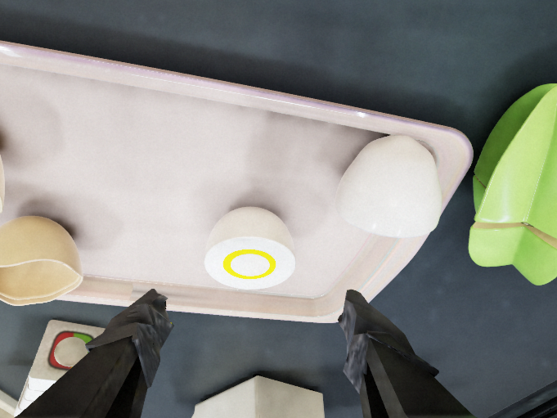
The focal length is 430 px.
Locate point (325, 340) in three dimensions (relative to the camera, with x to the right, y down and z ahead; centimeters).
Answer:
(3.4, 9.3, 30.3)

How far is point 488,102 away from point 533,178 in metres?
0.03

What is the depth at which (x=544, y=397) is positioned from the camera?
16.09 inches

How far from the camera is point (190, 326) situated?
28.4 cm

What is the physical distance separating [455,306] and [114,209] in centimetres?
21.0

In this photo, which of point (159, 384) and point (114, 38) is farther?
point (159, 384)

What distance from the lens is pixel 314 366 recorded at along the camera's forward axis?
13.30 inches

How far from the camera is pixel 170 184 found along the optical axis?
0.594ft

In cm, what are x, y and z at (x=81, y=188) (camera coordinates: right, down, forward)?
(-8.4, -0.9, 18.2)

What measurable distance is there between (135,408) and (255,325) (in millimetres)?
160

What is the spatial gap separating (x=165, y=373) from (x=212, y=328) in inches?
3.58

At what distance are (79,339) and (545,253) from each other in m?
0.26

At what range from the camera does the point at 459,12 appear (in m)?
0.13

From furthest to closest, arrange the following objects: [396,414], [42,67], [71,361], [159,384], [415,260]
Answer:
[159,384] → [71,361] → [415,260] → [42,67] → [396,414]

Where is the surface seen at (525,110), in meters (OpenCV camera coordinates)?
(0.084, -0.033, 0.146)

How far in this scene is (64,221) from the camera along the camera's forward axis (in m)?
0.20

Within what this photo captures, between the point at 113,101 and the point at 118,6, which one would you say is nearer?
the point at 118,6

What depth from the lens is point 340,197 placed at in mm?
158

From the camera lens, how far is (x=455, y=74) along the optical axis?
0.483 ft

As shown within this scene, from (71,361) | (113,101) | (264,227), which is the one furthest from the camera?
(71,361)

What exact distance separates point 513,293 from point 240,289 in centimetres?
16.4

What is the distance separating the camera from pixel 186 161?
0.562 ft
